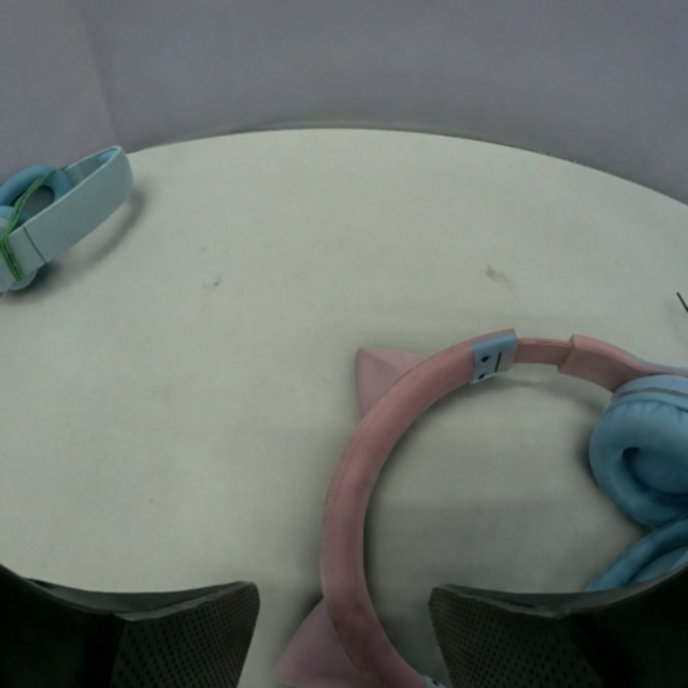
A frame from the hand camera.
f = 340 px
| the light blue headphones located at (32, 238) depth value (cm) | 19 |
| pre-approach end effector alignment for the light blue headphones located at (32, 238) (cm; count left and up as positive) | 25, 14 |
| wrist frame vert delta from the gripper's centerline to pixel (610, 221) (cm; use signs: + is up) | 17 |
| fingers closest to pixel (212, 287) or pixel (267, 455) | pixel (267, 455) |
| hand lateral shift for pixel (610, 221) (cm; use signs: + is left) | -28 |
